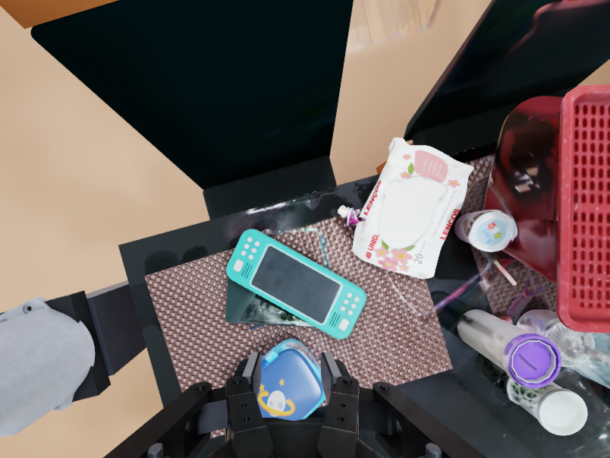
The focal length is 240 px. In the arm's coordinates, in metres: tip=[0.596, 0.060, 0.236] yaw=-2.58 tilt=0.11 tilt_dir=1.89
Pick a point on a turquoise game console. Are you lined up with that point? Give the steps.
Turquoise game console: pixel (340, 304)
Going straight down, the gripper lands at: (292, 289)
Gap right in the picture: about 0.074 m
Gap up in the picture: about -0.024 m
Picture right, in the arm's axes = (cos(yaw), sin(yaw)) = (cos(-2.58), sin(-2.58)) = (-0.846, -0.533)
Picture up, in the arm's axes = (-sin(yaw), cos(yaw)) = (0.533, -0.846)
Move = gap right * picture right + gap up * picture up = 0.074 * (-0.846, -0.533) + (-0.024) * (0.533, -0.846) = (-0.075, -0.019) m
New position = tip + move = (0.596, 0.060) + (-0.075, -0.019) = (0.521, 0.041) m
Length of the move = sqrt((-0.075)^2 + (-0.019)^2) = 0.077 m
Lined up (within 0.02 m)? 0.077 >= 0.02, so no
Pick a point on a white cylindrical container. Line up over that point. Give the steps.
White cylindrical container: pixel (493, 330)
Going straight down, the gripper lands at: (292, 289)
Gap right in the picture: about 0.281 m
Gap up in the picture: about -0.047 m
Picture right, in the arm's axes = (cos(yaw), sin(yaw)) = (cos(-2.58), sin(-2.58)) = (-0.846, -0.533)
Picture up, in the arm's axes = (-sin(yaw), cos(yaw)) = (0.533, -0.846)
Move = gap right * picture right + gap up * picture up = 0.281 * (-0.846, -0.533) + (-0.047) * (0.533, -0.846) = (-0.263, -0.110) m
New position = tip + move = (0.596, 0.060) + (-0.263, -0.110) = (0.333, -0.050) m
Length of the move = sqrt((-0.263)^2 + (-0.110)^2) = 0.285 m
Lined up before the move (within 0.02 m)? 0.285 >= 0.02, so no
